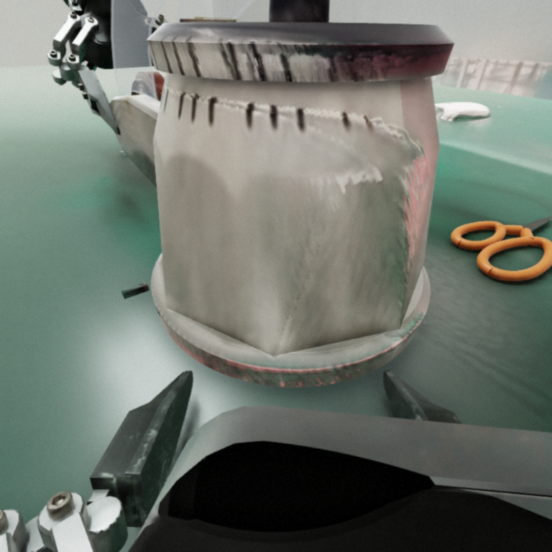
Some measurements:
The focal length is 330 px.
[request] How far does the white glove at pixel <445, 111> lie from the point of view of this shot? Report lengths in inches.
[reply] 25.1 in
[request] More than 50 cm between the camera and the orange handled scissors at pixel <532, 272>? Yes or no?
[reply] No
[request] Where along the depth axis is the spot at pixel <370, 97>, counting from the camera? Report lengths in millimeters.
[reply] 106 mm
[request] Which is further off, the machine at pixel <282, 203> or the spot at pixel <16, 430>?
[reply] The spot at pixel <16, 430>
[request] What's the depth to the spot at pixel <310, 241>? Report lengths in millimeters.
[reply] 118 mm
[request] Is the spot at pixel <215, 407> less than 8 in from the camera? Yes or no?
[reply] Yes
